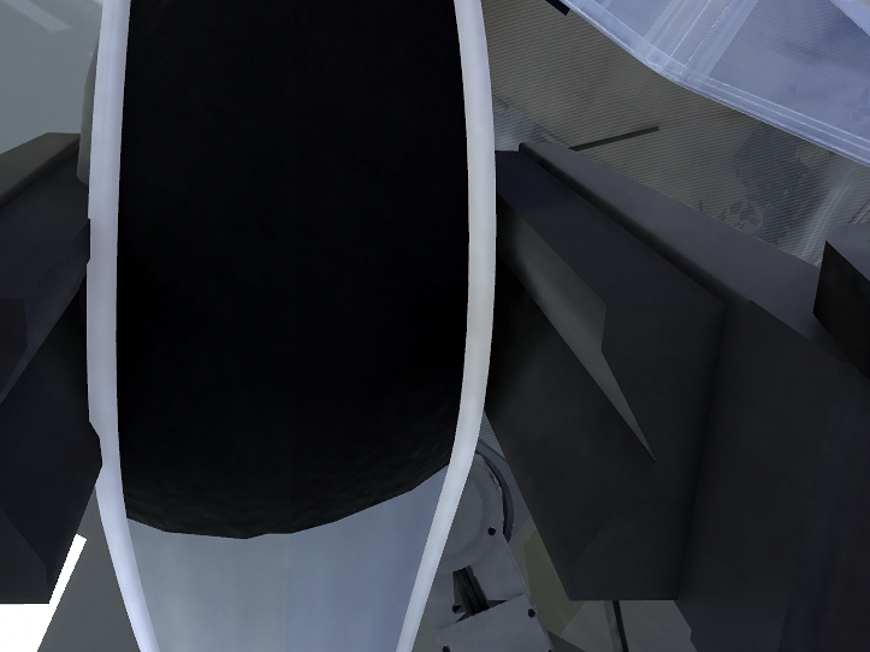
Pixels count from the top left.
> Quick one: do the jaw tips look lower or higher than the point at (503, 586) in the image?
Higher
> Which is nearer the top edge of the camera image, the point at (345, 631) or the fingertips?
The fingertips
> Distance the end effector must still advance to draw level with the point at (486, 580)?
26.8 cm
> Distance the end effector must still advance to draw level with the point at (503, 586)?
26.5 cm
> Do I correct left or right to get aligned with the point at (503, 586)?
Right
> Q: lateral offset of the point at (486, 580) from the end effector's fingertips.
Right: 8.6 cm
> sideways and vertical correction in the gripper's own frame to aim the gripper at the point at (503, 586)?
Right: 9.3 cm, down: 24.0 cm
